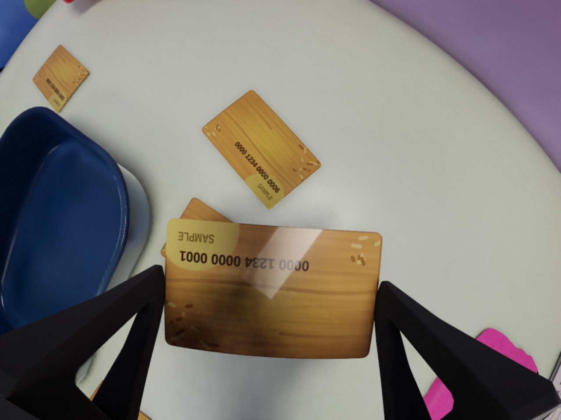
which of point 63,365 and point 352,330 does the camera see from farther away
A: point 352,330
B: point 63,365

A

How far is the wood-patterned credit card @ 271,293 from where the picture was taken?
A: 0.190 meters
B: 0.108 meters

B

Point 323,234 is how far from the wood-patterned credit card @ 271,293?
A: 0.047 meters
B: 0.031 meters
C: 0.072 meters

B

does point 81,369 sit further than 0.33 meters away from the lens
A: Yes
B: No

B

